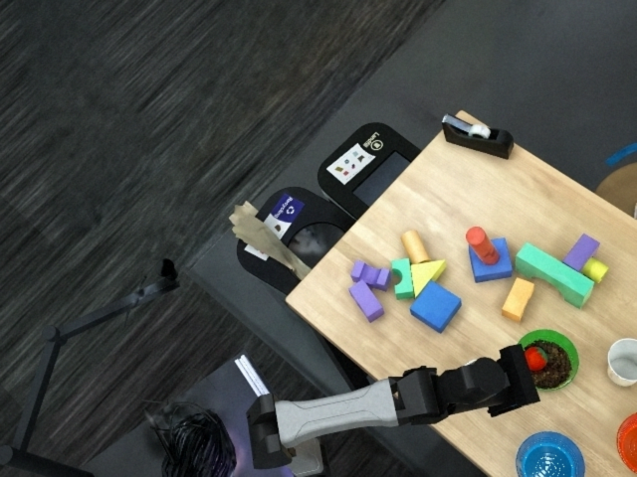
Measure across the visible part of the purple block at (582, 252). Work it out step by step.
Actual size ≈ 7.4 cm
Edges: (571, 268), (593, 239)
Size in pixels = √((593 − 571)² + (268 − 239)²) = 36 px
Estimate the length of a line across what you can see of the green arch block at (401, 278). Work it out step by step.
Actual size ≈ 8.2 cm
Edges: (399, 259), (405, 298)
Size in pixels = √((405 − 399)² + (298 − 259)²) = 39 px
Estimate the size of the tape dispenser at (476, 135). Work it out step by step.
Actual size ≈ 16.1 cm
Edges: (441, 125), (513, 147)
Size in pixels = √((513 − 441)² + (147 − 125)²) = 75 px
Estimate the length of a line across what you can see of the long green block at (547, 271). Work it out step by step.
Actual size ≈ 15.7 cm
Edges: (517, 254), (589, 296)
Size in pixels = √((589 − 517)² + (296 − 254)²) = 83 px
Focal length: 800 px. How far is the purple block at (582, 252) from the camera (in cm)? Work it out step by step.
Depth = focal length × actual size ÷ size in pixels = 800 × 7.4 ÷ 36 = 164.4 cm
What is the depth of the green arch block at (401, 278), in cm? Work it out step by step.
Depth = focal length × actual size ÷ size in pixels = 800 × 8.2 ÷ 39 = 168.2 cm
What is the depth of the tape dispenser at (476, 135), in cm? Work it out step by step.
Depth = focal length × actual size ÷ size in pixels = 800 × 16.1 ÷ 75 = 171.7 cm
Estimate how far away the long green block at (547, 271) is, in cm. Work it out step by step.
Depth = focal length × actual size ÷ size in pixels = 800 × 15.7 ÷ 83 = 151.3 cm
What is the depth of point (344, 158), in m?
2.36
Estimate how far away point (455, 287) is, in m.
1.65
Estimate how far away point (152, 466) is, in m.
1.73
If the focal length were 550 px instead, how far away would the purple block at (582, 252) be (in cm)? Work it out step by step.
Depth = focal length × actual size ÷ size in pixels = 550 × 7.4 ÷ 36 = 113.1 cm
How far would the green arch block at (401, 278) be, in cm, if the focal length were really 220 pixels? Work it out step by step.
Depth = focal length × actual size ÷ size in pixels = 220 × 8.2 ÷ 39 = 46.3 cm
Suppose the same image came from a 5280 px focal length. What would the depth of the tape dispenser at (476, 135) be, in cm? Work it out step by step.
Depth = focal length × actual size ÷ size in pixels = 5280 × 16.1 ÷ 75 = 1133.4 cm
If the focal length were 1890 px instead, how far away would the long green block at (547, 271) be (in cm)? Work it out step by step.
Depth = focal length × actual size ÷ size in pixels = 1890 × 15.7 ÷ 83 = 357.5 cm
